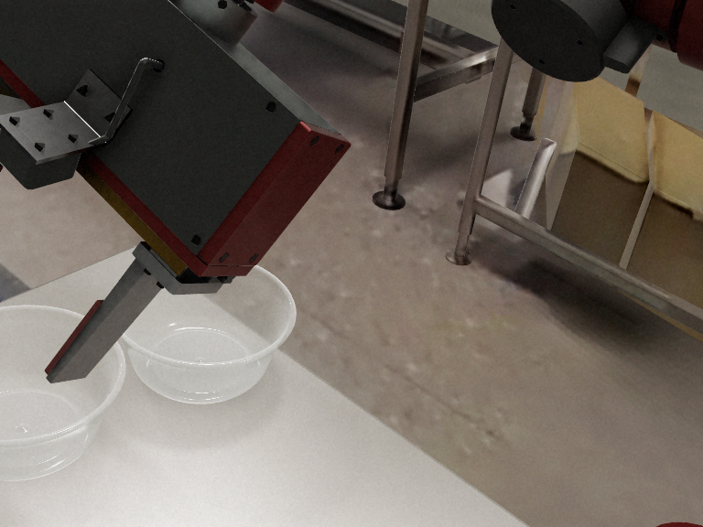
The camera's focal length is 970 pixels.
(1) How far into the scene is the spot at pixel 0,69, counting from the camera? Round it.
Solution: Roughly 41 centimetres
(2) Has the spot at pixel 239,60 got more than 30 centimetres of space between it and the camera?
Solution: Yes
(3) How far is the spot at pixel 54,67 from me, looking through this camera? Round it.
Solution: Roughly 40 centimetres
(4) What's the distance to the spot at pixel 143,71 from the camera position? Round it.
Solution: Roughly 39 centimetres
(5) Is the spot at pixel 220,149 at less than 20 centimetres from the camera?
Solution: No
